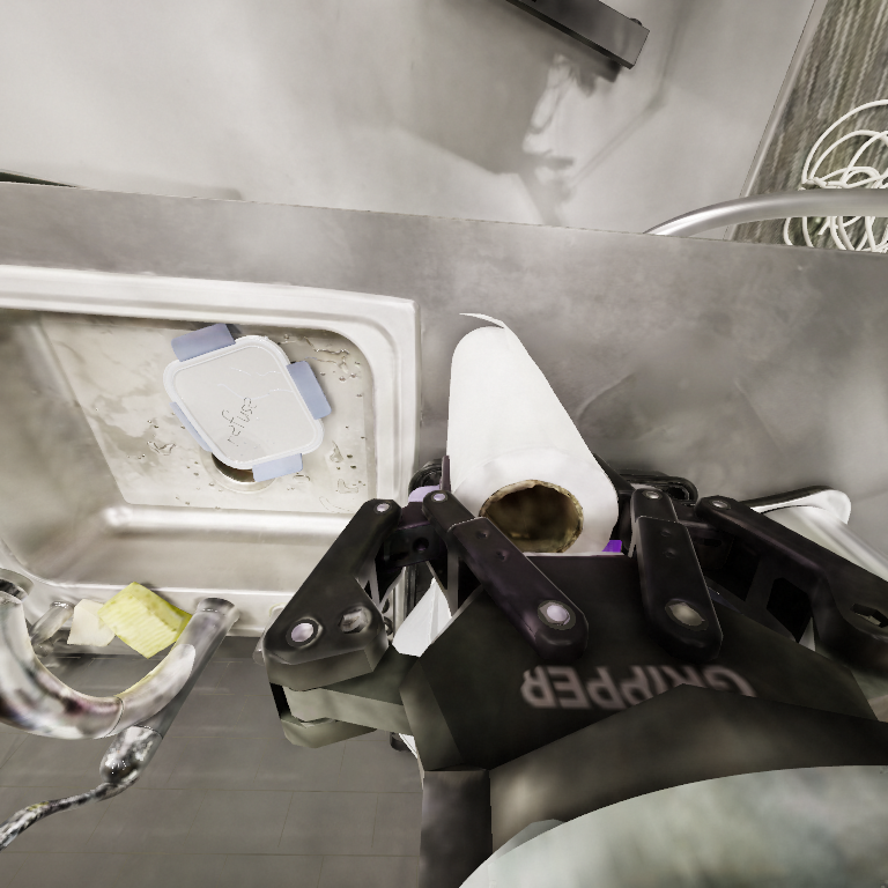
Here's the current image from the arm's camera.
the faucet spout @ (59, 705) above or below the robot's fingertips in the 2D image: below
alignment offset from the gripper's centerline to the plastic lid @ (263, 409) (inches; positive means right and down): [-11.1, 2.3]
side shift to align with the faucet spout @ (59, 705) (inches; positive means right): -13.0
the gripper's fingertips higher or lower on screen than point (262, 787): higher
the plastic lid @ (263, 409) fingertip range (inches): 16.5
